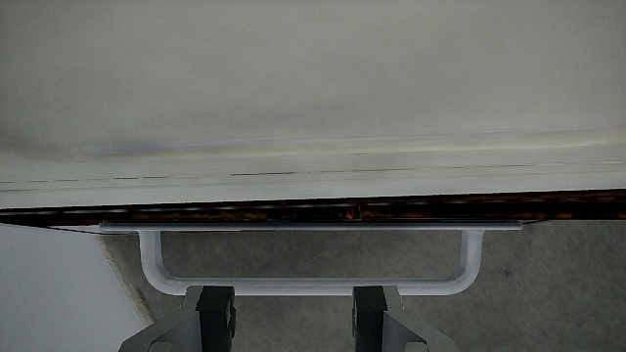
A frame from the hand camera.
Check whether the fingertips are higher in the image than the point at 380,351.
Yes.

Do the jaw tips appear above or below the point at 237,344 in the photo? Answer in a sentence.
The jaw tips appear above the point at 237,344 in the photo.

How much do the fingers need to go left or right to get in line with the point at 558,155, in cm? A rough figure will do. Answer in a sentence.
The lateral move that lines the hand up with the point at 558,155 is 9 centimetres to the right.

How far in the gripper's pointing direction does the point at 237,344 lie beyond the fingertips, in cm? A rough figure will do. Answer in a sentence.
In the gripper's forward direction, the gap from the tips to the point at 237,344 measures 19 centimetres.

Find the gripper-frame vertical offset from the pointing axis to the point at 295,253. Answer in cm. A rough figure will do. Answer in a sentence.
In the gripper frame, the vertical correction needed to align with the point at 295,253 is 10 centimetres down.

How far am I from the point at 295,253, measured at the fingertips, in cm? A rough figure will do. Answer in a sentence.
The gap between the jaw tips and the point at 295,253 is about 25 centimetres.

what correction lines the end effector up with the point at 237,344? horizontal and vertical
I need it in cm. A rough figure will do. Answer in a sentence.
The gripper is lined up with the point at 237,344 once it moves 5 centimetres to the left and 16 centimetres down.

